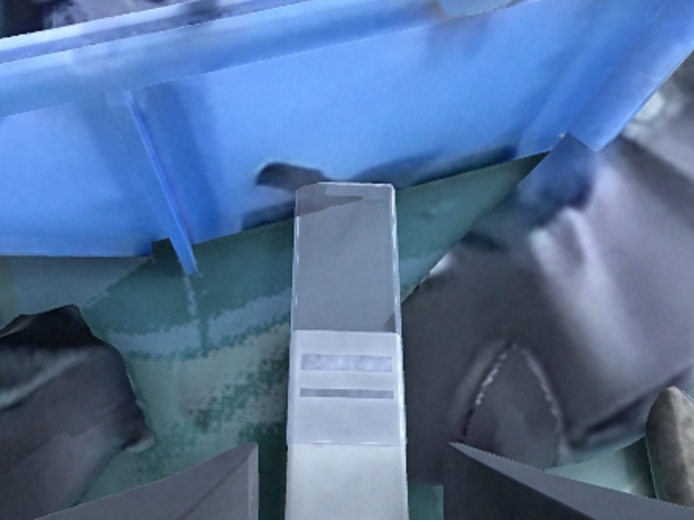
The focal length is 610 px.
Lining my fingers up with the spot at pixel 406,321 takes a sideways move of 1.4 centimeters right.
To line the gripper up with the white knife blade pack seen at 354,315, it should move 0.2 centimeters right and 2.4 centimeters up.
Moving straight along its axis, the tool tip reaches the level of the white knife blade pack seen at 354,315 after 1.8 centimeters.
